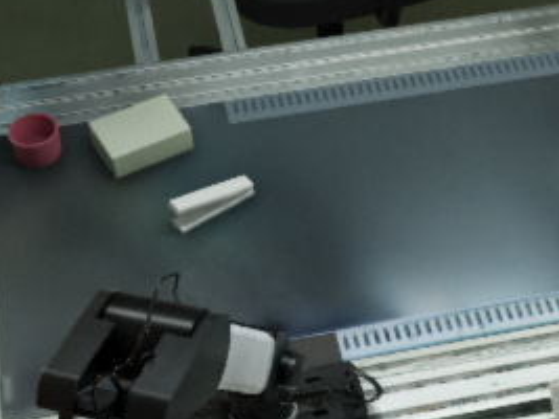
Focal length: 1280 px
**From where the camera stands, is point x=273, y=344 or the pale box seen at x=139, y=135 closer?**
point x=273, y=344

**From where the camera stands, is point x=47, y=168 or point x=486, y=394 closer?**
point x=486, y=394

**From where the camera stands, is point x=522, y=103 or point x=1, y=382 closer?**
point x=1, y=382

